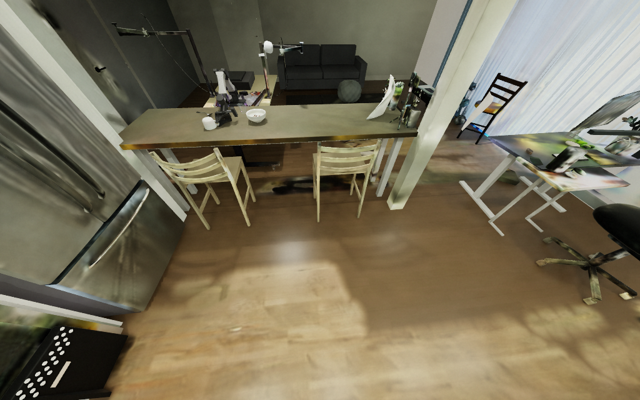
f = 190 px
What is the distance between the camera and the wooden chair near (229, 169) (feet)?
5.4 ft
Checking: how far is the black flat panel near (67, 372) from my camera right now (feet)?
3.3 ft
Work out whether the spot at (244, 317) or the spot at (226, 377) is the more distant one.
the spot at (244, 317)
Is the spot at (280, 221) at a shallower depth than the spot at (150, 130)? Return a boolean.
false
